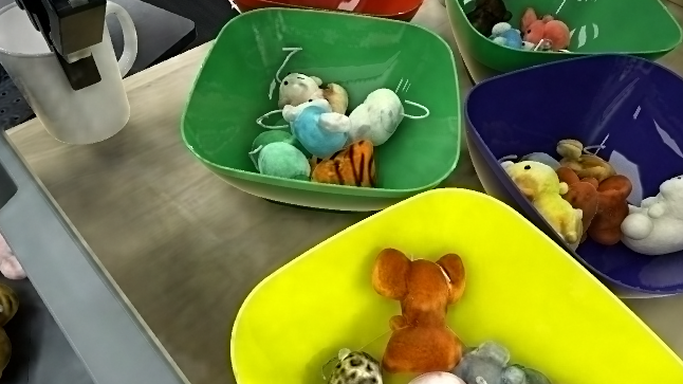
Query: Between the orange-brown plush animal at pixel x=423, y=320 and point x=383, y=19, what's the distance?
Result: approximately 26.4 cm
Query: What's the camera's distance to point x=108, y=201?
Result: approximately 34.4 cm
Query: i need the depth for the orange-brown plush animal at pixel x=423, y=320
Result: approximately 25.5 cm
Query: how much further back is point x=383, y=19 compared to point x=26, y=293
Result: approximately 12.0 cm
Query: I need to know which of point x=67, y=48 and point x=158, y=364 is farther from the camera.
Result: point x=67, y=48
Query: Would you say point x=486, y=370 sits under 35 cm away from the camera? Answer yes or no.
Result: yes
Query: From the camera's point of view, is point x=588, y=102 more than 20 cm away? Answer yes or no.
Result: yes
